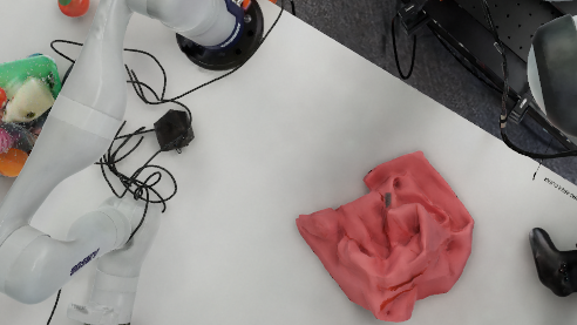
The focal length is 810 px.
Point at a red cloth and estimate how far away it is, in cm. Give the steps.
Position in the image: (375, 243)
Endpoints: (335, 280), (455, 195)
Size in the image = sqrt((455 - 335)**2 + (280 - 195)**2) = 147 px
Physical size ~ 24.3 cm
Distance = focal length * physical size / size in the image = 810 * 24.3 / 147 = 133.9 cm
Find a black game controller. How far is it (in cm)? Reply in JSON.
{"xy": [549, 268], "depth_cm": 127.2}
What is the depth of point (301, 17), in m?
2.208
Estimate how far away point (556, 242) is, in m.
1.321
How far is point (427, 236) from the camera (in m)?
1.251
